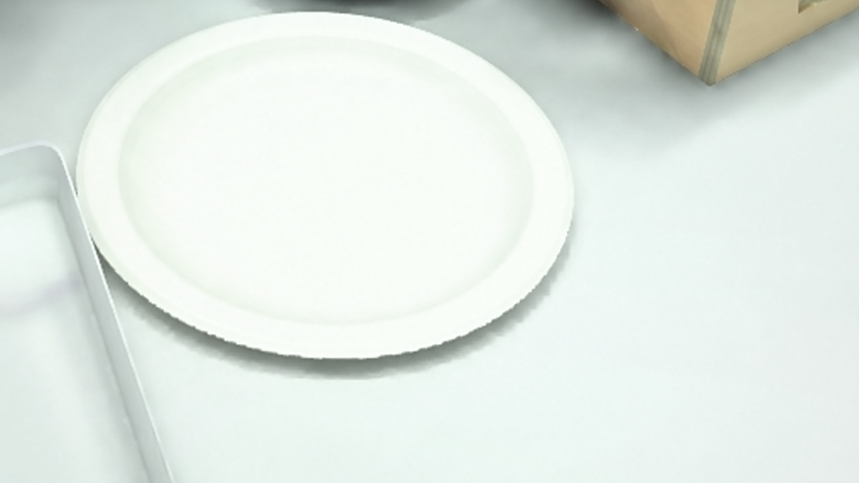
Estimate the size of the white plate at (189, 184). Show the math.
Actual size ≈ 22.1 cm
Edges: (76, 185), (573, 185)
Apparent size = 573 - 76 = 497 px
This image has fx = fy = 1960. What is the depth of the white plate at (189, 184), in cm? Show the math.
Distance = focal length * actual size / apparent size = 1960 * 22.1 / 497 = 87.2 cm
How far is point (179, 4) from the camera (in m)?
0.978
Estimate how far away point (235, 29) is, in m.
0.945
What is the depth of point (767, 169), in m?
0.930
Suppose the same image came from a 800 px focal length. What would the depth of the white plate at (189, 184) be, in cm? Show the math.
Distance = focal length * actual size / apparent size = 800 * 22.1 / 497 = 35.6 cm
